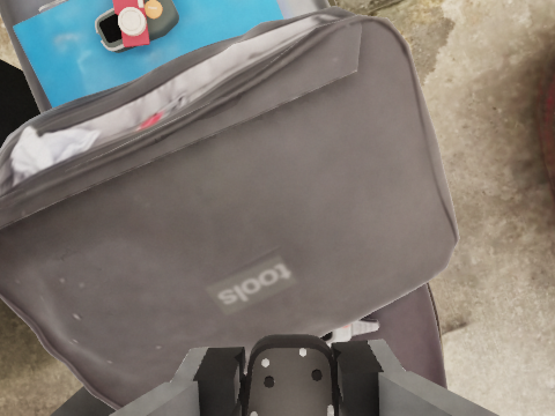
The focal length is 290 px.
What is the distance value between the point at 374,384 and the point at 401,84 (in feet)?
0.409

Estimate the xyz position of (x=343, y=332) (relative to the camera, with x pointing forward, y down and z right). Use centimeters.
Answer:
(26.3, 11.2, 6.1)

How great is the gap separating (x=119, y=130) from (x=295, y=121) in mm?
84

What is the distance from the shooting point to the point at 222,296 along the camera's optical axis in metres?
0.135

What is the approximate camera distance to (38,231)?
128 mm

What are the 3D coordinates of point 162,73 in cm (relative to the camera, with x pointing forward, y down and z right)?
(16.3, -7.4, -6.3)

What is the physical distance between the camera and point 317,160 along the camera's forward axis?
0.419ft

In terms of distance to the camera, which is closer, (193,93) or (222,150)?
(222,150)

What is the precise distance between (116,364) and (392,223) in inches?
6.26

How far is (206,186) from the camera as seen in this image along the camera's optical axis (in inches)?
4.74

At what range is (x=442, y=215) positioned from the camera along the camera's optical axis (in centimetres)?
17.7

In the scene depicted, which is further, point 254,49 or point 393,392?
point 254,49

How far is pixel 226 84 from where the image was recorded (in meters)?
0.128

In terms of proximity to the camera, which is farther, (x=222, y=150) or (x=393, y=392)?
(x=222, y=150)

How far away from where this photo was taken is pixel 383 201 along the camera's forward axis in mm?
148

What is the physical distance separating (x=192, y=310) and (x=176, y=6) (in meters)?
0.211

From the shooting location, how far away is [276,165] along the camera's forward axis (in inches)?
4.90
